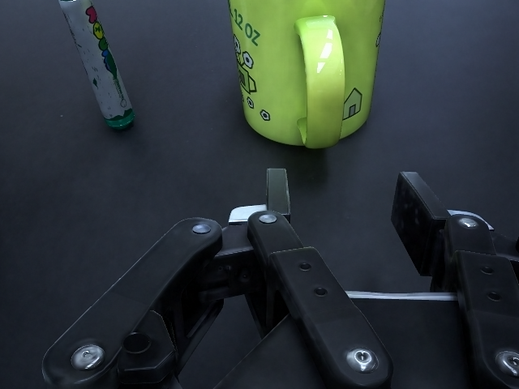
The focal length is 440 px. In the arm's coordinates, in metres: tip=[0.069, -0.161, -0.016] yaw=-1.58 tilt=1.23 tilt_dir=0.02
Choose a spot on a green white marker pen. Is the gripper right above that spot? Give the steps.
Green white marker pen: at (75, 14)
Spot straight below the gripper: (333, 265)
Gap right in the picture ≈ -0.129 m
Gap up in the picture ≈ 0.114 m
Picture right, in the arm's axes = (cos(yaw), sin(yaw)) = (cos(-1.58), sin(-1.58)) = (-0.009, -1.000)
Picture up, in the arm's axes = (-sin(yaw), cos(yaw)) = (1.000, -0.009)
Move = gap right · picture right + gap up · picture up = -0.129 · (-0.009, -1.000) + 0.114 · (1.000, -0.009) = (0.115, 0.128) m
Target = tip + move = (0.069, -0.161) + (0.115, 0.128) = (0.184, -0.033) m
Distance to move = √(0.115² + 0.128²) = 0.172 m
Lined up (within 0.02 m)? 0.172 ≥ 0.02, so no
